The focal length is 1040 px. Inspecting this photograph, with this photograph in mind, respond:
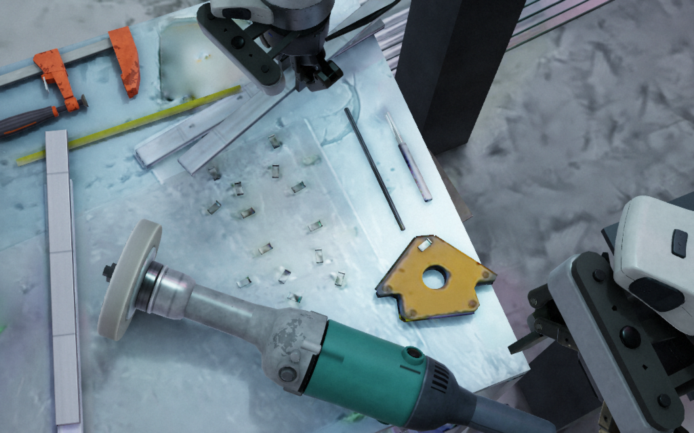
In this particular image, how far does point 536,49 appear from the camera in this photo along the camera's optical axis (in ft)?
7.626

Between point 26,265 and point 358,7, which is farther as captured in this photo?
point 358,7

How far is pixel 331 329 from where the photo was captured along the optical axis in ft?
3.702

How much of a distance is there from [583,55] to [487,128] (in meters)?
0.290

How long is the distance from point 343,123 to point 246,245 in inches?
7.91

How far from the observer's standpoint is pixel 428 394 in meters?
1.120

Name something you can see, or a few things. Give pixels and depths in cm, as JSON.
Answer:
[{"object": "power polisher", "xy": [138, 281], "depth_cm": 111.6}, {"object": "orange bar clamp", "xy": [15, 124], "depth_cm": 126.3}, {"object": "thin metal rod", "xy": [383, 189], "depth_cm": 127.6}, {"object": "yellow-orange welding magnet", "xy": [471, 275], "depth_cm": 123.5}, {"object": "metal profile bar", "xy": [60, 230], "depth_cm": 122.1}]

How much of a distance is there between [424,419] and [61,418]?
0.399 metres

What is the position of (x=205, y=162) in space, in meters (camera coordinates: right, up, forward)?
(-0.167, 0.064, 1.236)

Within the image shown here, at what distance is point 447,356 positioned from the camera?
1218 mm

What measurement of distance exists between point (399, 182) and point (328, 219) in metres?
0.101

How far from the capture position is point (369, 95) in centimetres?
132.4

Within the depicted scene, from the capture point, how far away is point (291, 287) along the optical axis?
1.235 metres

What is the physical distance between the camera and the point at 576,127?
2.267 meters

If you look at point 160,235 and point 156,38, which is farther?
point 156,38

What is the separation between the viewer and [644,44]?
2346 mm

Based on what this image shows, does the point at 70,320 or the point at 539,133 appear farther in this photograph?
the point at 539,133

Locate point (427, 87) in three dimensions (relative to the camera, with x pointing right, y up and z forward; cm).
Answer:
(14.8, 23.6, 190.7)
